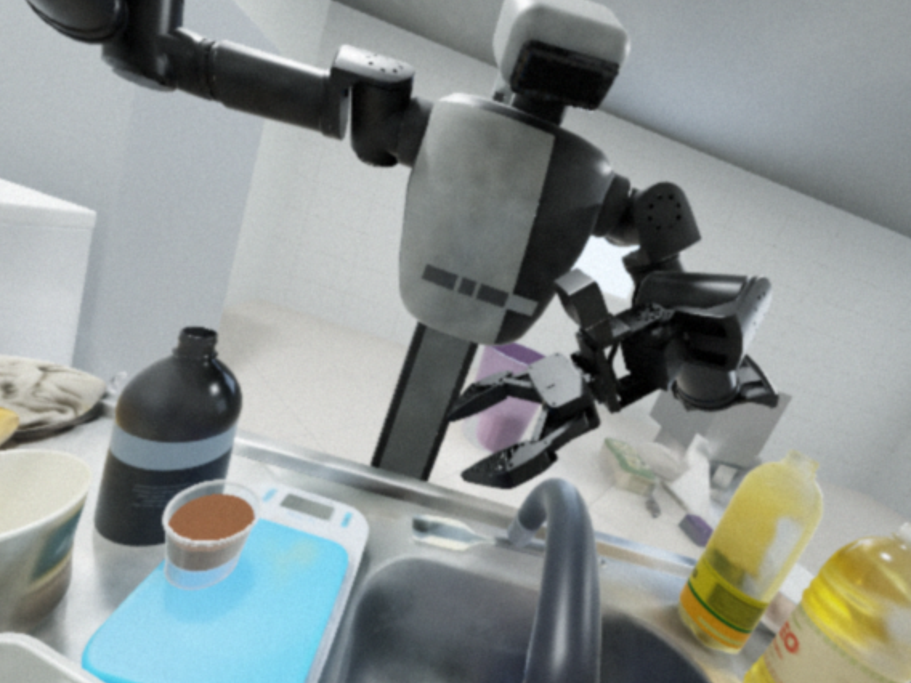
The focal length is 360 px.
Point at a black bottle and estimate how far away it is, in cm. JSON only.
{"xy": [164, 446], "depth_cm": 29.5}
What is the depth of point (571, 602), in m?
0.11
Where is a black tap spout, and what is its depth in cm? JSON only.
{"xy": [571, 622], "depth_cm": 10.6}
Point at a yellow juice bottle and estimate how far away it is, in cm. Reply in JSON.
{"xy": [783, 531], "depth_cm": 38.8}
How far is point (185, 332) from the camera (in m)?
0.32
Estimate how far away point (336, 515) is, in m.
0.40
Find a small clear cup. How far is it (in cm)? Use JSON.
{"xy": [209, 528], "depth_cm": 27.9}
